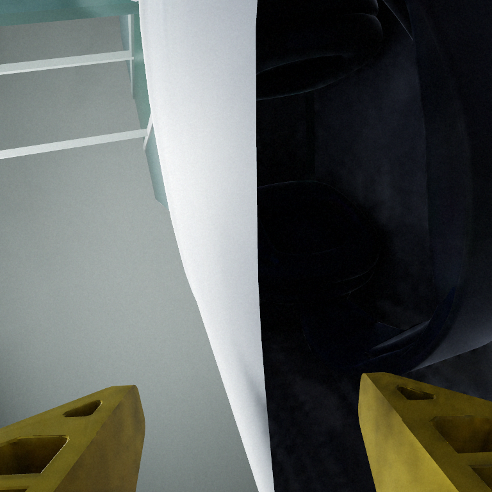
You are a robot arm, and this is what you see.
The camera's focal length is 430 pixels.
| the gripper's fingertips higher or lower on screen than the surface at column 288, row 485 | higher |
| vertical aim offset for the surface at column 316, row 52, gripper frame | up by 0.063 m |
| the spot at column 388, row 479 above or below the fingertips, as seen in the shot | below |
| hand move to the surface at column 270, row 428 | right by 0.012 m, down by 0.096 m, forward by 0.072 m |
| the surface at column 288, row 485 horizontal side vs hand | right |
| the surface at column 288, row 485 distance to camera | 0.175 m |
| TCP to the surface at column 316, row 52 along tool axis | 0.132 m |
